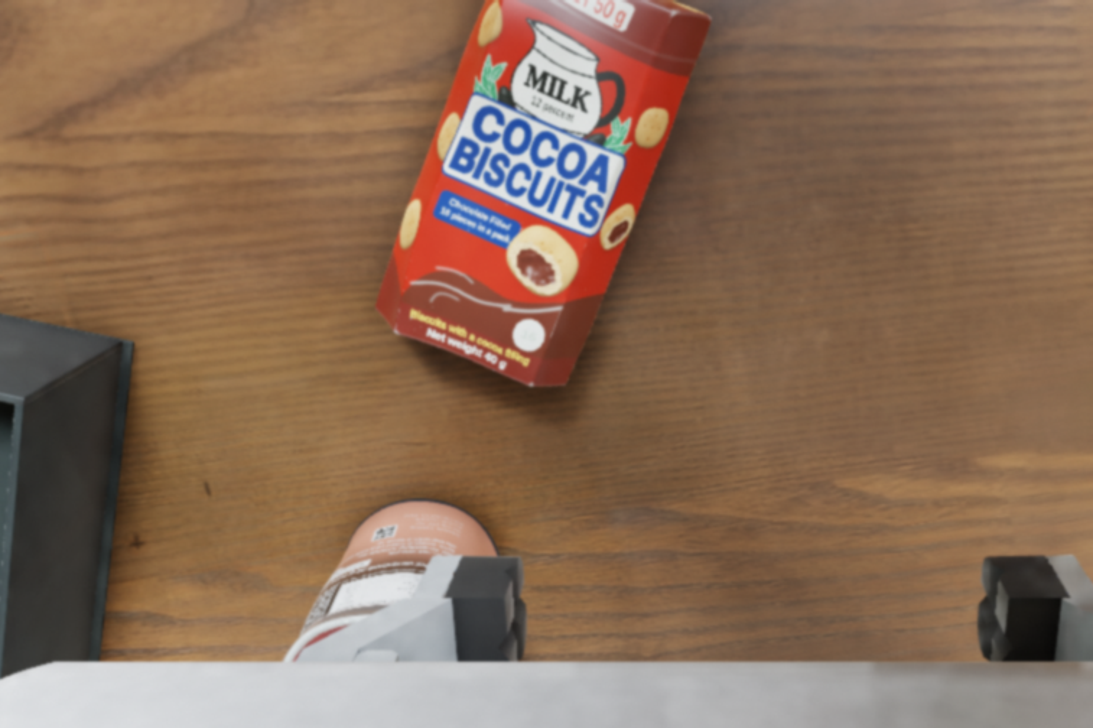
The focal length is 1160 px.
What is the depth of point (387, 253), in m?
0.448
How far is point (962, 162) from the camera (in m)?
0.455
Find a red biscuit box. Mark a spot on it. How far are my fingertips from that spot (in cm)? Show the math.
Where the fingertips would meet: pixel (752, 588), depth ≈ 20.0 cm
Red biscuit box: pixel (516, 172), depth ≈ 40.1 cm
Ahead = object depth − fingertip depth = 40.1 − 20.0 = 20.1 cm
Right of the fingertips ≈ -7.5 cm
Down from the fingertips ≈ -11.4 cm
Total distance = √(ahead² + right² + down²) = √(20.1² + (-7.5)² + (-11.4)²) = 24.3 cm
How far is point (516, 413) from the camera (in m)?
0.472
